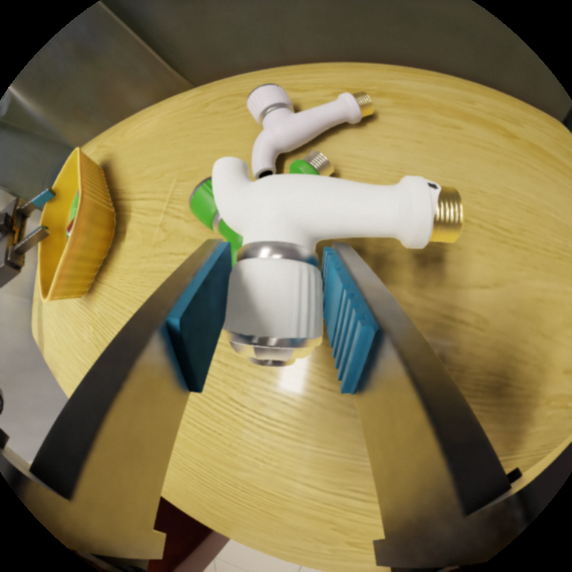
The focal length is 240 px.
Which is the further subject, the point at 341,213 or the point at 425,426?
the point at 341,213

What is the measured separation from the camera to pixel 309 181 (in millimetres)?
73

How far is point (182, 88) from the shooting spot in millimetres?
230

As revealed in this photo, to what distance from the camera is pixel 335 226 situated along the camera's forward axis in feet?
0.245

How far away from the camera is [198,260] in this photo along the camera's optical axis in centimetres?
6.1

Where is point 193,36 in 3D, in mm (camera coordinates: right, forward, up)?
(-102, 138, 276)

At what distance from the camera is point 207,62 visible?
0.601ft

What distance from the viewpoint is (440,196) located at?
61 mm

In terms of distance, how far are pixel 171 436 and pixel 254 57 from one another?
32.4 cm

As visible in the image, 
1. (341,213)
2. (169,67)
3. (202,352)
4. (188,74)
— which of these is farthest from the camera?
(188,74)

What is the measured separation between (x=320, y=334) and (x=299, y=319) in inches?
0.50

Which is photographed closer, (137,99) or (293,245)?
(293,245)

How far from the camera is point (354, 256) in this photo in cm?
6.8

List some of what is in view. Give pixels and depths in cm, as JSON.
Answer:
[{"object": "yellow storage box", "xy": [86, 251], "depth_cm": 18.9}, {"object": "white faucet", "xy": [276, 211], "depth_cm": 7.4}]

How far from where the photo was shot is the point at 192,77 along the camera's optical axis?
0.207 metres

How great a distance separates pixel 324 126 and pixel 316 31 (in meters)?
0.134

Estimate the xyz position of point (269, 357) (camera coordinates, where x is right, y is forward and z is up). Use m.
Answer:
(-0.005, 0.070, -0.022)

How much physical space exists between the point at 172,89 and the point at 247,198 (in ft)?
1.101
